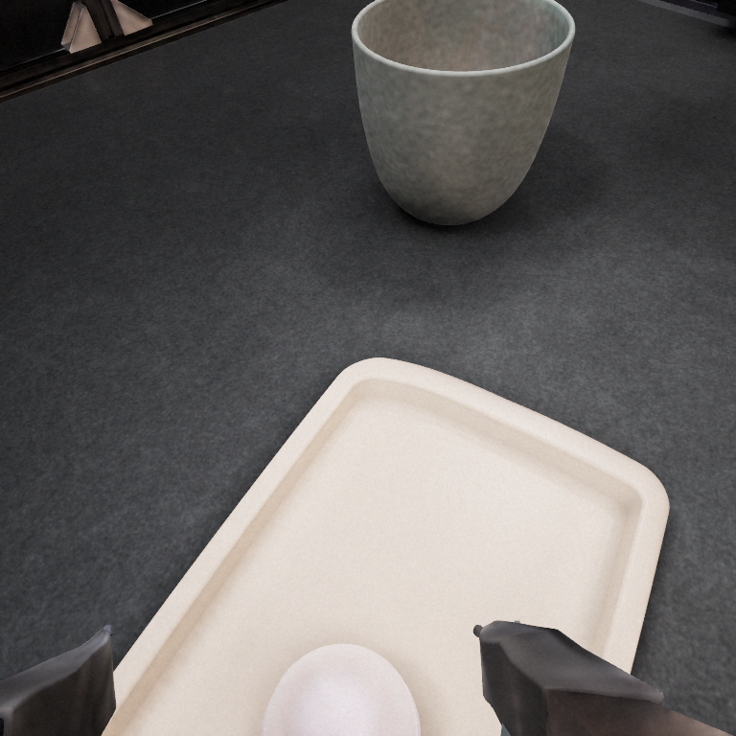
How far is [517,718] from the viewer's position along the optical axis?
8.2cm

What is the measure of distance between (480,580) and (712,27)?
519 millimetres

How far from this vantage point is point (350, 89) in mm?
433

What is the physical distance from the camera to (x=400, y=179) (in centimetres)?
29.2

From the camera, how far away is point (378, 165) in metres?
0.301

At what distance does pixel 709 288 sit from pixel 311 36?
1.311 ft

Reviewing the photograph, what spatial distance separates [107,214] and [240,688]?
11.34 inches

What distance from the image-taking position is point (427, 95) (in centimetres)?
24.4

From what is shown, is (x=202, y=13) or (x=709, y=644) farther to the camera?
(x=202, y=13)

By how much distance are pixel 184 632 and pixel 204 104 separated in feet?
1.258

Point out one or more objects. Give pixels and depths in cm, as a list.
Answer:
- grey cup (440,68): 32.7 cm

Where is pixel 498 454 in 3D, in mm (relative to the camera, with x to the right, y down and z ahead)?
(54, 36, 230)

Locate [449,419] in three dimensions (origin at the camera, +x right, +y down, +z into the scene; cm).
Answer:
(3.5, 2.2, 23.9)

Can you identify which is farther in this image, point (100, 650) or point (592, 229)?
point (592, 229)

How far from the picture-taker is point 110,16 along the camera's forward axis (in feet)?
1.514

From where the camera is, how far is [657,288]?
0.287 m

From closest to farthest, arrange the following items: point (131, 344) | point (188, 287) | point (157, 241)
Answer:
point (131, 344)
point (188, 287)
point (157, 241)

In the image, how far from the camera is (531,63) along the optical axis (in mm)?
237
